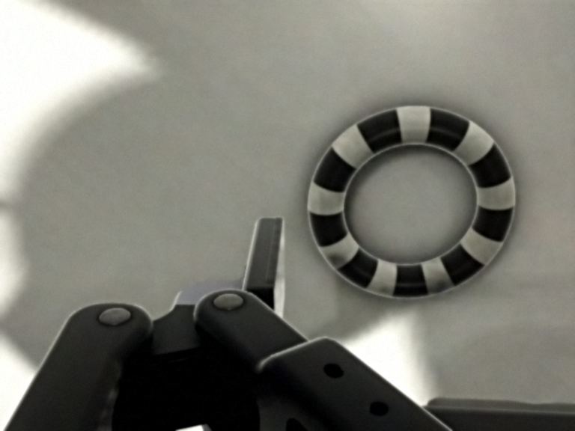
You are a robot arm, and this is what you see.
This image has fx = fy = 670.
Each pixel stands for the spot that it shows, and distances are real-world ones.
A straight line from the point at (195, 195) to the point at (527, 304) would be 0.112 m long.
A straight line from the point at (63, 102) to the point at (120, 89) would be 0.018 m long.
A straight line from the point at (457, 289) to the point at (83, 426) would be 0.154 m long.
Of the point at (558, 28) and the point at (83, 426), the one sitting further away is the point at (558, 28).
The distance between the lens and the point at (527, 304) is 0.218 m.
